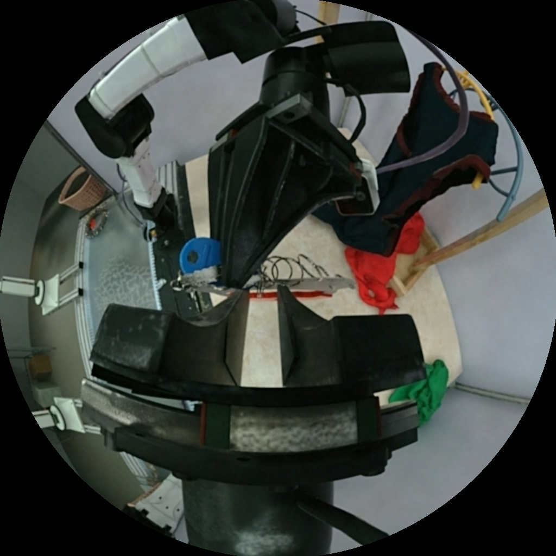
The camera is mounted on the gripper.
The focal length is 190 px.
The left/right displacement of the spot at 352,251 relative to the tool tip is 20 centimeters to the right.
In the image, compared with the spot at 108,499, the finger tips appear higher.
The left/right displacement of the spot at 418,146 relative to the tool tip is 27 centimeters to the right.
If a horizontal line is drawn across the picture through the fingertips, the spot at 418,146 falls above it.
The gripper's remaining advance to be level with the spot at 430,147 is 21 centimeters.
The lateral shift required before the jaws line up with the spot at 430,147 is 27 centimeters to the right.
